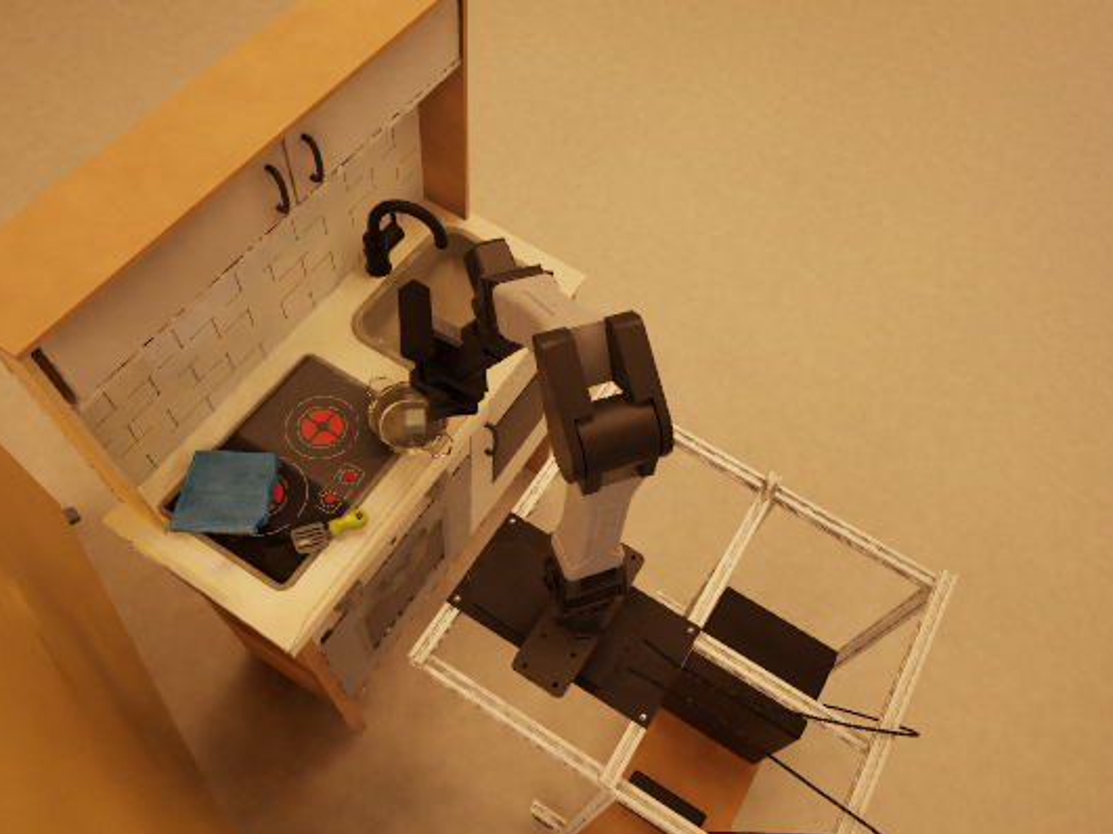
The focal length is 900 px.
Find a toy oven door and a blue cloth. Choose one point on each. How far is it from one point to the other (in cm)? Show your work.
Toy oven door: pixel (403, 571), depth ~ 123.0 cm
Blue cloth: pixel (246, 487), depth ~ 109.2 cm
Difference across the image ~ 20.4 cm
Depth difference = 123.0 - 109.2 = 13.8 cm
Total distance = sqrt(difference across the image**2 + depth difference**2) = sqrt(20.4**2 + 13.8**2) = 24.6 cm
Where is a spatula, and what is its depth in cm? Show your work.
Location: (334, 531)
Opposite edges: (293, 543), (368, 519)
Span in pixels = sqrt((368 - 293)**2 + (543 - 519)**2) = 79 px
Physical span ~ 8.9 cm
Depth = focal length * physical span / span in pixels = 900 * 8.9 / 79 = 101.4 cm
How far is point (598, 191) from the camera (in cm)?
232.7
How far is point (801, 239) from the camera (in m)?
2.329
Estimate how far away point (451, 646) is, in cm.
171.5
